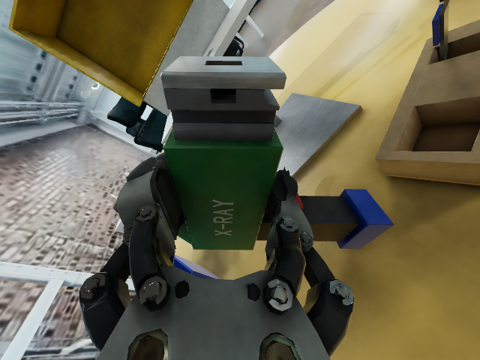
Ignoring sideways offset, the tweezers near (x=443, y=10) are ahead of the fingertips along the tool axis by 109 millimeters.
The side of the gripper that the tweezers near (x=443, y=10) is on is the right.
